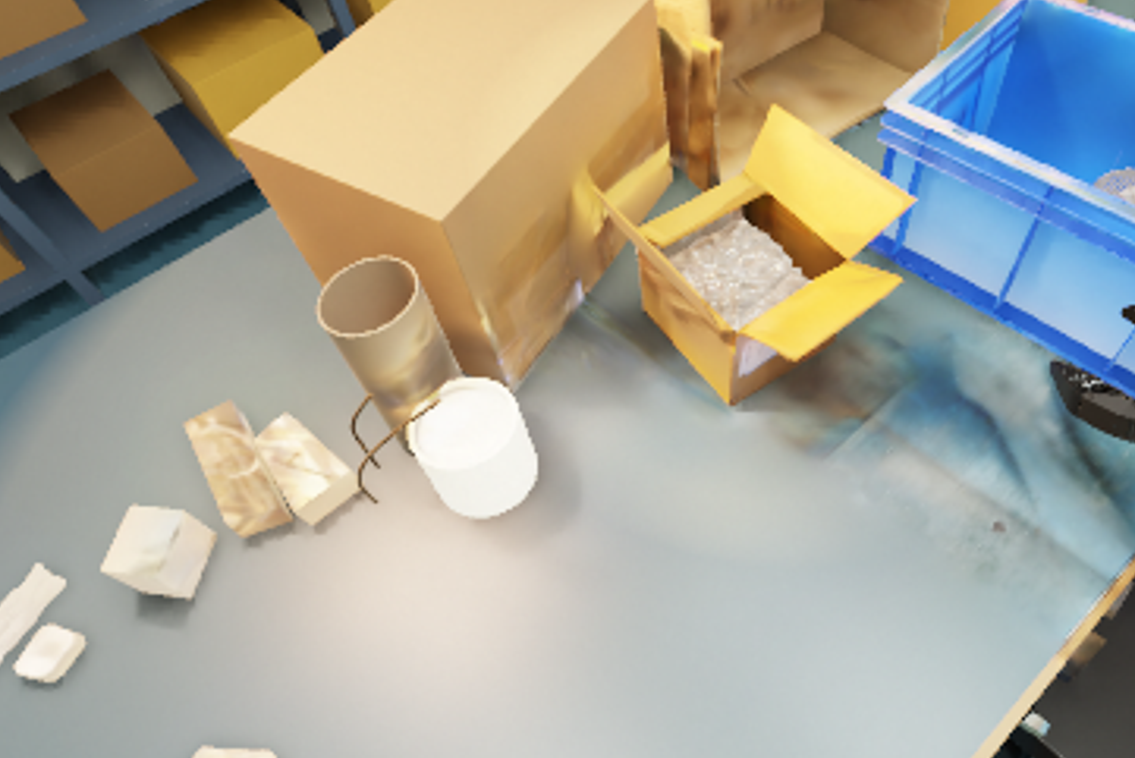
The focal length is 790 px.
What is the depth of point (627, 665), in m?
0.753
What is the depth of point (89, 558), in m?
0.849
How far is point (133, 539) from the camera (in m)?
0.785
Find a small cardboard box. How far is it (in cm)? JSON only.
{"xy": [800, 206], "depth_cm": 87.4}
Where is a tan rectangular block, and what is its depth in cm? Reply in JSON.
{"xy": [243, 460], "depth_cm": 86.3}
